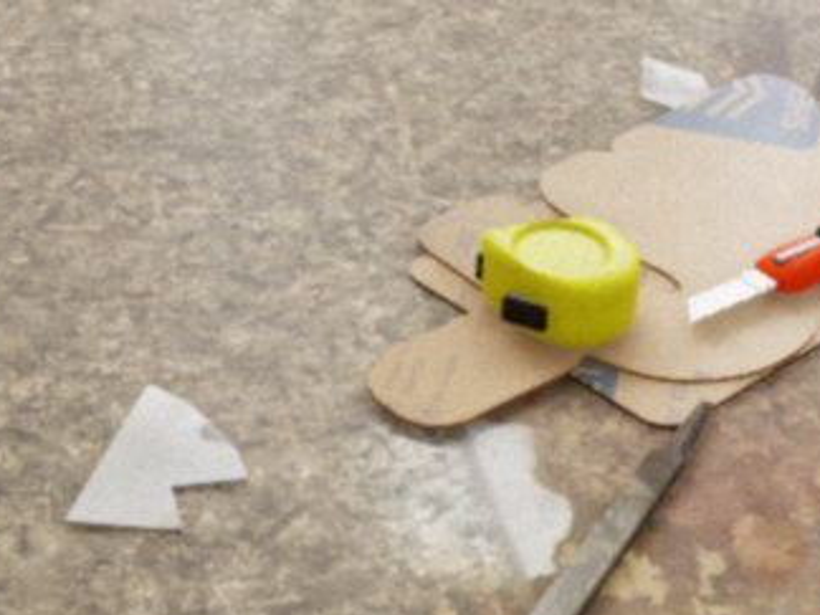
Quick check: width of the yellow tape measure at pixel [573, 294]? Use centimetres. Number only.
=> 8.8
